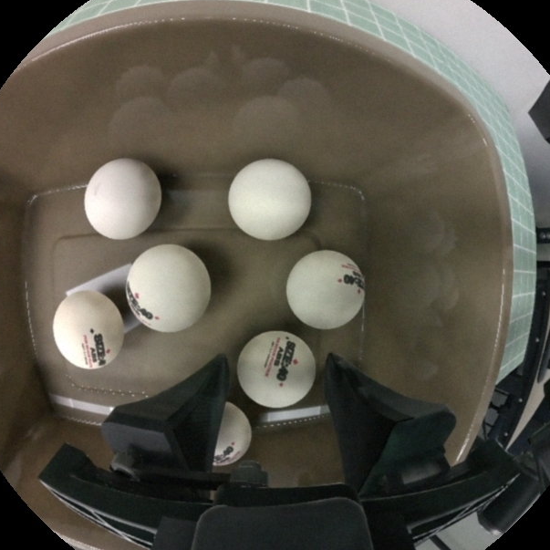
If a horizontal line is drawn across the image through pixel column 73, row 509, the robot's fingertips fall above it.
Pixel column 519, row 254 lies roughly 41.4 centimeters from the fingertips.
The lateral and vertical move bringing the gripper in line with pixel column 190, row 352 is 5.1 centimeters left and 0.1 centimeters up.
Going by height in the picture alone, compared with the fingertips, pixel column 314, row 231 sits higher.
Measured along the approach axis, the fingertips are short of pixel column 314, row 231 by 4.1 centimeters.
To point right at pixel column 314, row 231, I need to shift 2.1 centimeters right and 6.7 centimeters up.
